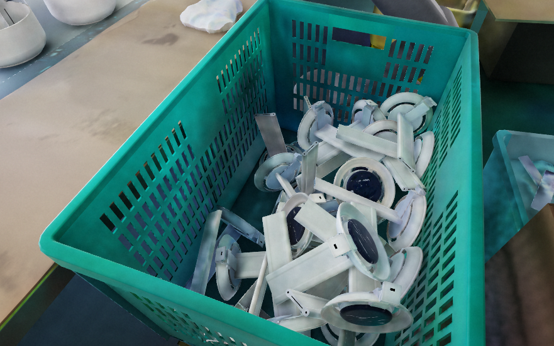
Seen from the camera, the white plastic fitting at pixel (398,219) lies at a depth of 61.8 centimetres.
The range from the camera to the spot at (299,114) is 97.0 centimetres.
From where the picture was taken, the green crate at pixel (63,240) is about 40.2 centimetres away.
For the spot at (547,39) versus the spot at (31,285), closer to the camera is the spot at (31,285).
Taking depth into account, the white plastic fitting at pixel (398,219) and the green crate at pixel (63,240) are 53.0 centimetres apart.
